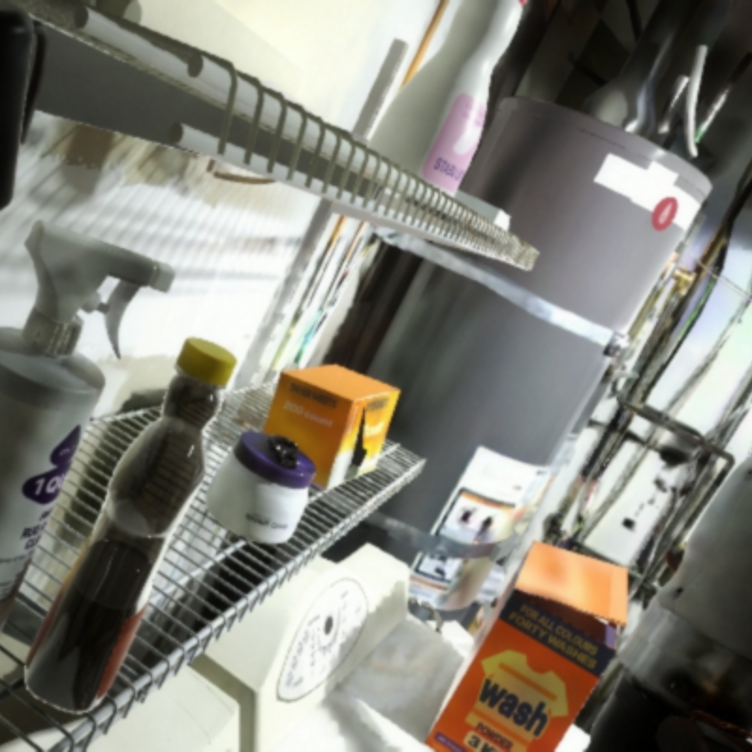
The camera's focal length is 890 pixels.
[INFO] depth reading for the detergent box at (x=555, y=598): 1.219 m
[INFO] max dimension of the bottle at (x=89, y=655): 0.222 m
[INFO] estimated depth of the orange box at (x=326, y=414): 1.096 m
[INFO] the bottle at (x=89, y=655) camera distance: 0.539 m
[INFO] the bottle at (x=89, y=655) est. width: 0.048 m
